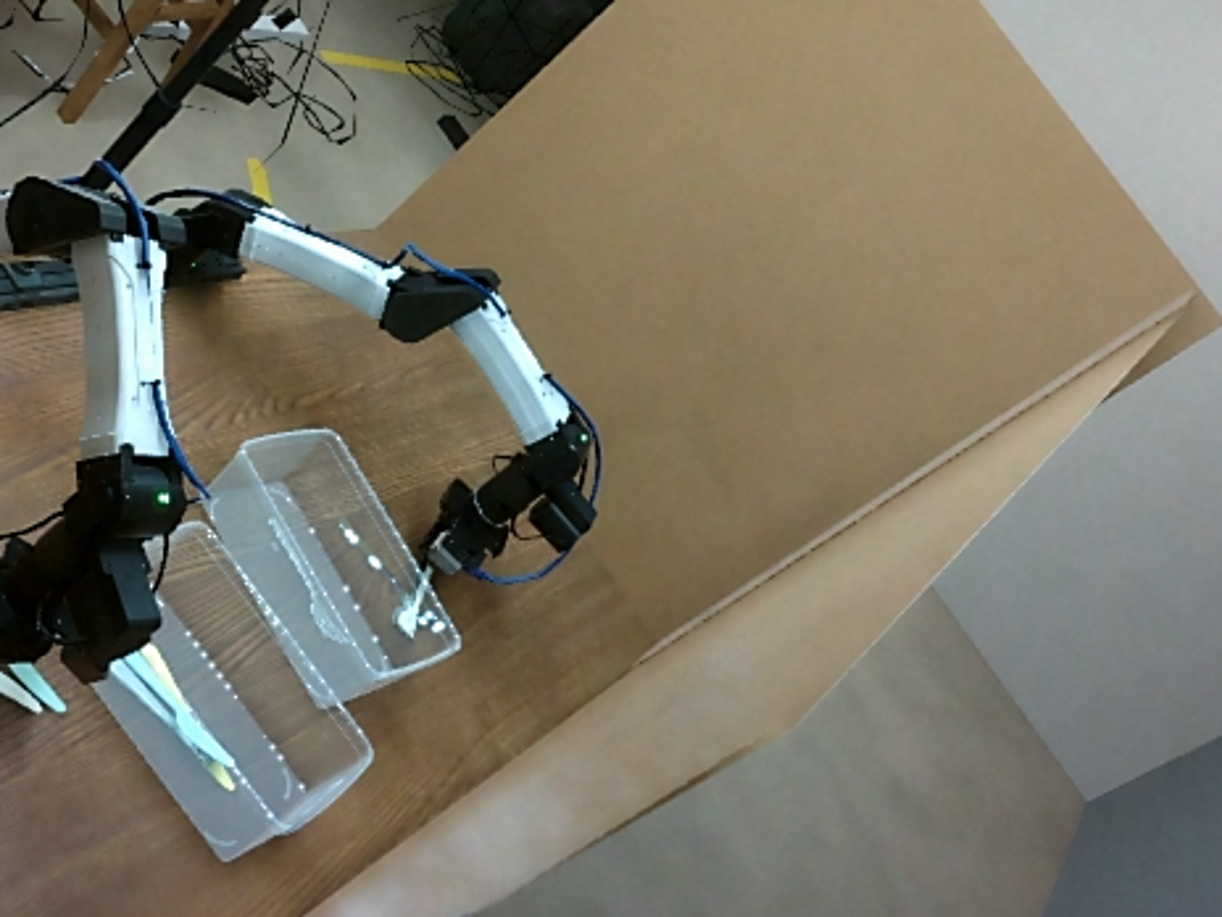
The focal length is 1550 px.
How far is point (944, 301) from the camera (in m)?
2.066
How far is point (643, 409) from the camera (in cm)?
229.8
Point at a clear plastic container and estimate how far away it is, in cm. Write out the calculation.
Location: (240, 699)
Endpoints: (139, 751), (291, 637)
Apparent span = sqrt((291 - 139)**2 + (751 - 637)**2) = 190 px
Actual span ~ 19.7 cm
Depth = focal length * actual span / apparent span = 1550 * 19.7 / 190 = 160.7 cm
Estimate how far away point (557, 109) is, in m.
2.279
